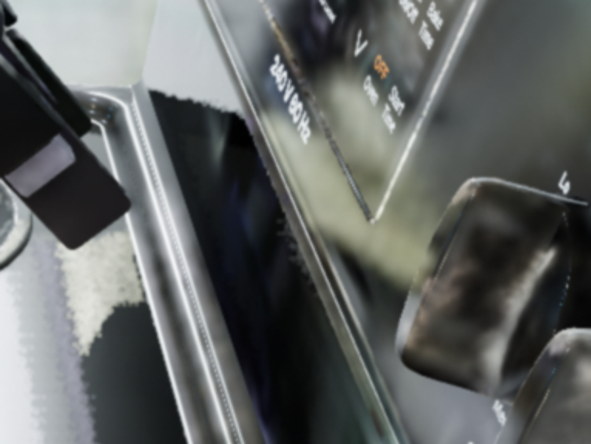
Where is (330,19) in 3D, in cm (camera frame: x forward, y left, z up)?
(72.3, -1.2, 6.9)

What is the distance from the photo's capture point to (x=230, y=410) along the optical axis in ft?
2.808

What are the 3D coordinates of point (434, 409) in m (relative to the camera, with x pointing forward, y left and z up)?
(0.567, -0.037, -0.050)

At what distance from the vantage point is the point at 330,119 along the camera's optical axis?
2.289 feet

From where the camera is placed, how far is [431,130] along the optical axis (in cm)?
61.7

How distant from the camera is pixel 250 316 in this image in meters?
0.867

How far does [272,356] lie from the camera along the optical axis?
0.829 meters

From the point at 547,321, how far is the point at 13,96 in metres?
0.136

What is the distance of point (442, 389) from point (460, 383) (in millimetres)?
50

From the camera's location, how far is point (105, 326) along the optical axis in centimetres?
92.8

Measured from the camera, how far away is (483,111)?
58.6 centimetres

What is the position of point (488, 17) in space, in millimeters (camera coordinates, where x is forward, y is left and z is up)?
(600, -54, 58)

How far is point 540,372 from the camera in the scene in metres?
0.440

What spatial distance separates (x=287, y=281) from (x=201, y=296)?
122 mm

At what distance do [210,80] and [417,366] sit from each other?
489 millimetres

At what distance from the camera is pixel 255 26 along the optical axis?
80.1cm

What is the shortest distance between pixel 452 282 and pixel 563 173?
0.050m
